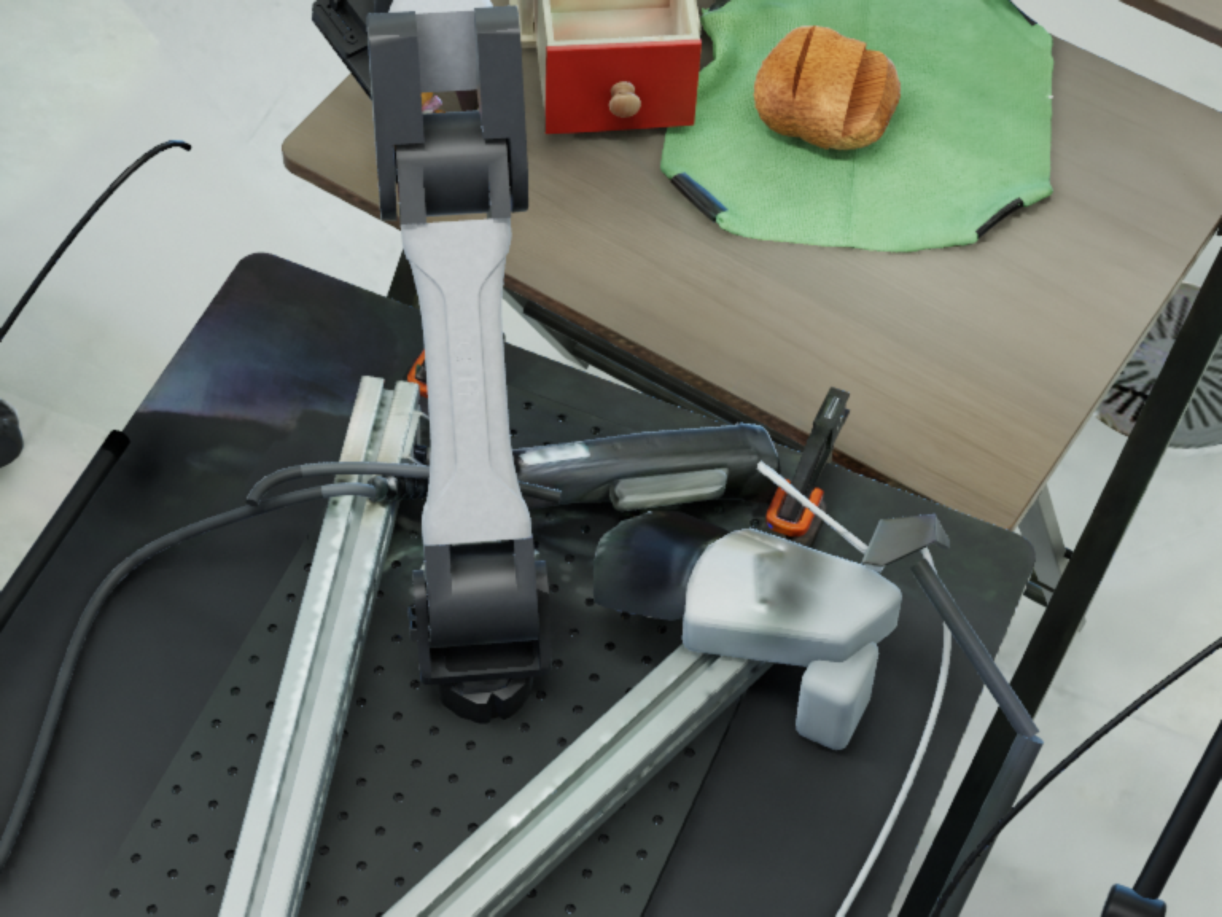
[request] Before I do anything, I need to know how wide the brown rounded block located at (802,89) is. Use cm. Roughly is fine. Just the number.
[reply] 11
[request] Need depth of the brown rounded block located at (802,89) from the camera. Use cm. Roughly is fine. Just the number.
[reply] 188
